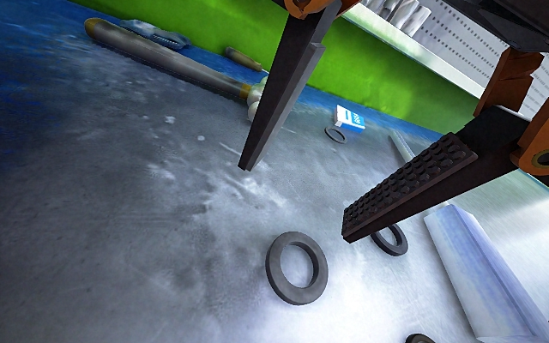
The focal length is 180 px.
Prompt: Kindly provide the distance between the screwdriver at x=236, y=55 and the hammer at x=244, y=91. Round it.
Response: 14 centimeters.

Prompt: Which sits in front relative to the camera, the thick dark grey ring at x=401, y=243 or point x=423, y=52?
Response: The thick dark grey ring at x=401, y=243.

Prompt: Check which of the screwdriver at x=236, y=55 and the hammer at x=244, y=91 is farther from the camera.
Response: The screwdriver.

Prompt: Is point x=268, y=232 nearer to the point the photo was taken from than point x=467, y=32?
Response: Yes.

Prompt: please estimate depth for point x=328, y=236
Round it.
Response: 15 centimeters.

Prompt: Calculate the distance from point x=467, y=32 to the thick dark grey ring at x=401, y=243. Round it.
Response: 50 centimeters.

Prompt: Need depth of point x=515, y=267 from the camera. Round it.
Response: 23 centimeters.

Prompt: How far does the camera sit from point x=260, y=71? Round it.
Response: 34 centimeters.

